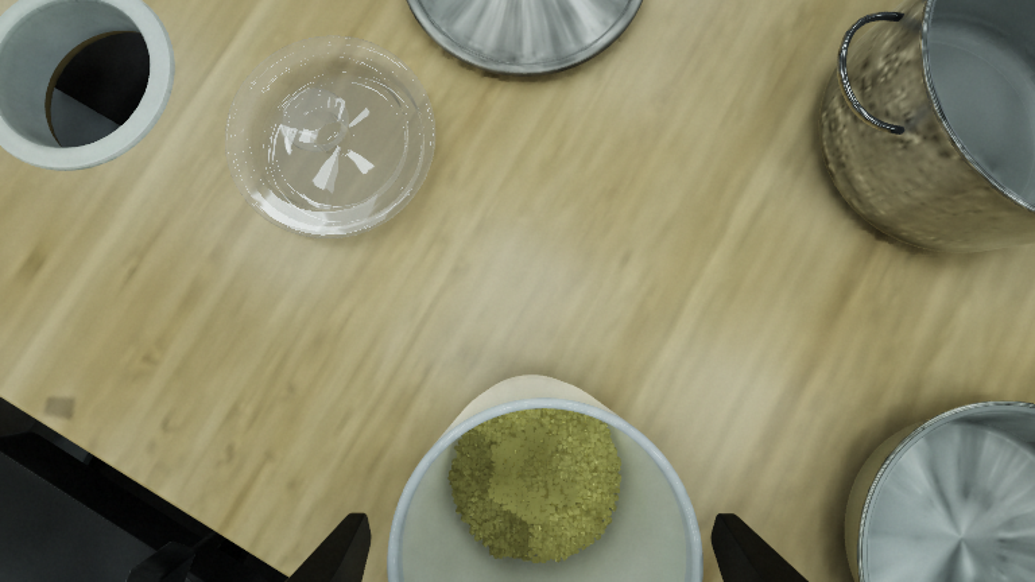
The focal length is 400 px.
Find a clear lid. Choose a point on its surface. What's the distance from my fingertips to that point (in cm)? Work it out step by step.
Where the fingertips would meet: pixel (541, 526), depth: about 10.0 cm
Clear lid: pixel (302, 131), depth: about 15.7 cm
Forward = object depth - fingertip depth = 15.7 - 10.0 = 5.7 cm
Right of the fingertips: about -9.1 cm
Down from the fingertips: about -12.3 cm
Distance = sqrt(forward^2 + right^2 + down^2) = sqrt(5.7^2 + (-9.1)^2 + (-12.3)^2) = 16.3 cm
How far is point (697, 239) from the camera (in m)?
0.182
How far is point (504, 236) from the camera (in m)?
0.183
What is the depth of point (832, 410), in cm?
17.6
